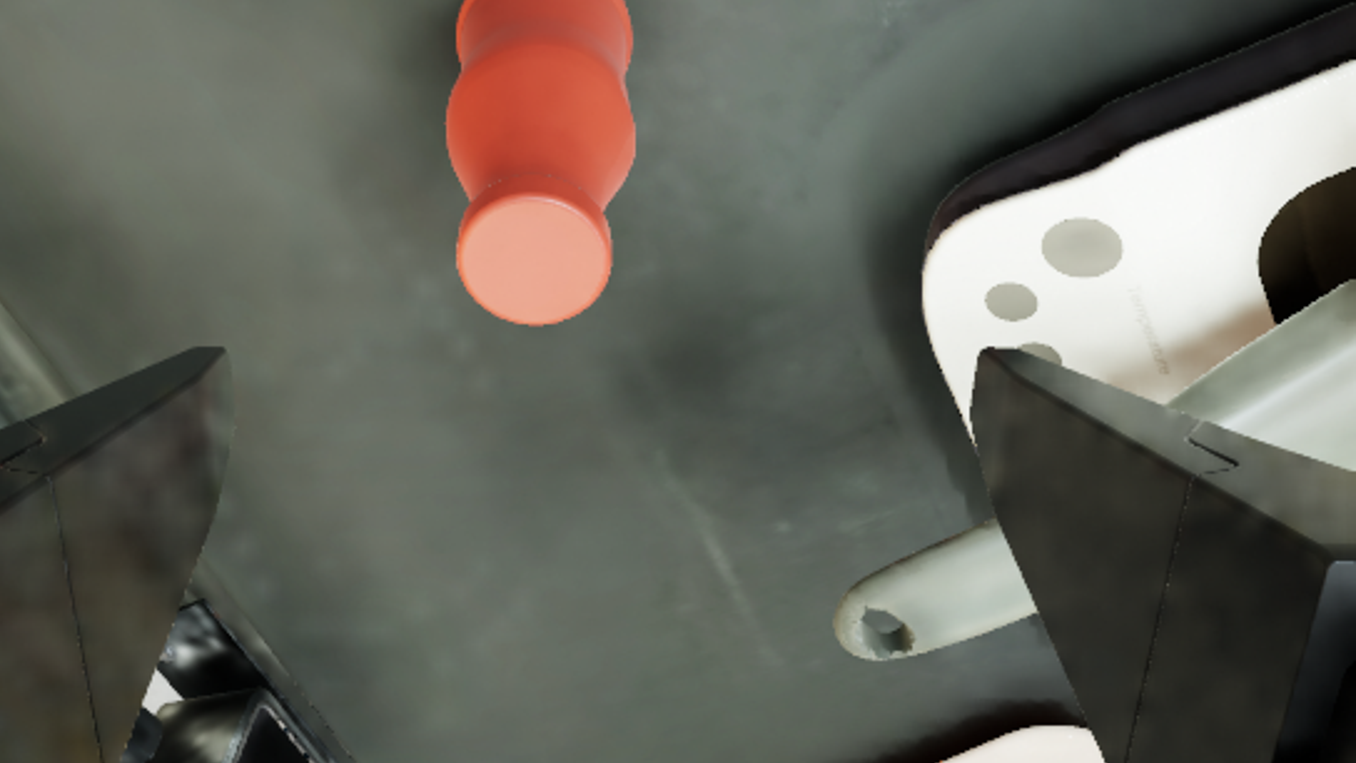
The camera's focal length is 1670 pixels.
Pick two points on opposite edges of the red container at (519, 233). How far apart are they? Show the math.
Actual size ≈ 2.8 cm
Opposite edges: (446, 138), (635, 138)
Size in pixels = 635 − 446 = 189 px
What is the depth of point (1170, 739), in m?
0.15
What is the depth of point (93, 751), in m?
0.16
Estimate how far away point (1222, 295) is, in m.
0.28
